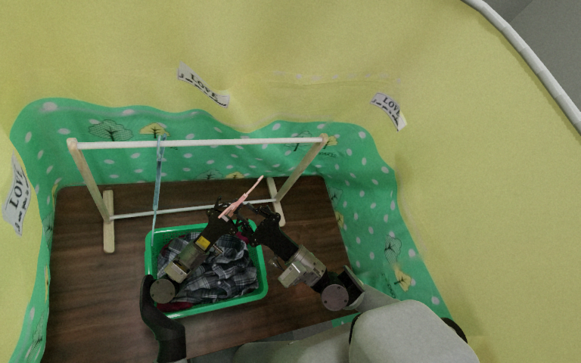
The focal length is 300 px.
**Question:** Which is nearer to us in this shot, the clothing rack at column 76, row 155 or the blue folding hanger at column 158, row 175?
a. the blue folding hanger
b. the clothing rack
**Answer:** b.

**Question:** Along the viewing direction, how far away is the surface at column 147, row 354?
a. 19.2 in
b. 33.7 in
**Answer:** b.

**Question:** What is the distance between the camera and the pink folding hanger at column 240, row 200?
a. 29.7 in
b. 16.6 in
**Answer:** a.

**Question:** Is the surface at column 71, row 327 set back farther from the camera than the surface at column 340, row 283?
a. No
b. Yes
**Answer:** b.

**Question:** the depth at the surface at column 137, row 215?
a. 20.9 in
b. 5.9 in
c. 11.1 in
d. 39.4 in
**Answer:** d.

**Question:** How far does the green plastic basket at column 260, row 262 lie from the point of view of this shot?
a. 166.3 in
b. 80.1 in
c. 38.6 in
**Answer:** c.

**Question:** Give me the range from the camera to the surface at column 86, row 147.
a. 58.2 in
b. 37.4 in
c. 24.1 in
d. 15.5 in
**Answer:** c.

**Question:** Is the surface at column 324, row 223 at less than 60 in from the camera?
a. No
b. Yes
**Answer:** b.

